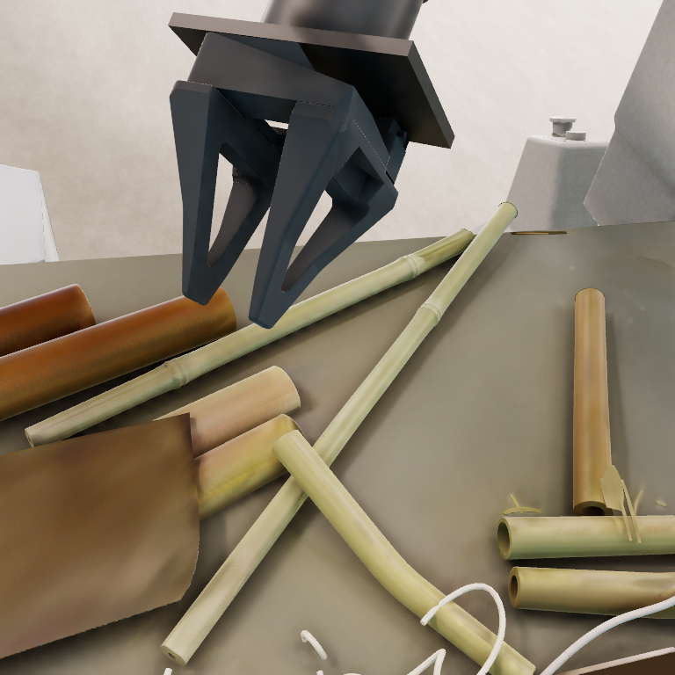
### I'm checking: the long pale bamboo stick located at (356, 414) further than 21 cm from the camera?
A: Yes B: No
A

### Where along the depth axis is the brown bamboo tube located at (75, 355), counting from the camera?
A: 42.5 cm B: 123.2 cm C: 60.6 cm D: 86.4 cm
A

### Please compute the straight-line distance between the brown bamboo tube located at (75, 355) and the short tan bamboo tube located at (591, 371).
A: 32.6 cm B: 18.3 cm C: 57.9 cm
A

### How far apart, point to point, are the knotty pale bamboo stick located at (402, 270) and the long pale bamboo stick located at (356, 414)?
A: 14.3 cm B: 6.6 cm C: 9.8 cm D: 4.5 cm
A

